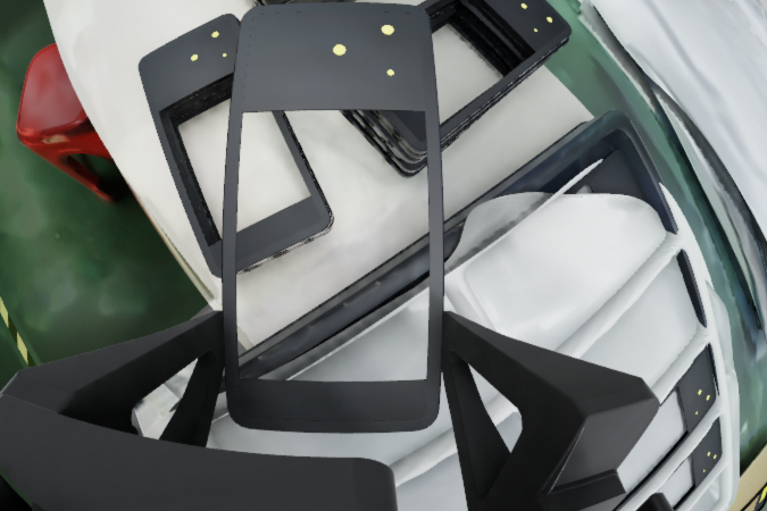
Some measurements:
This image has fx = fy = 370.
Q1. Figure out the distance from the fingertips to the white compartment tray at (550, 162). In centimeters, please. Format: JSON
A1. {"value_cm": 16.8}

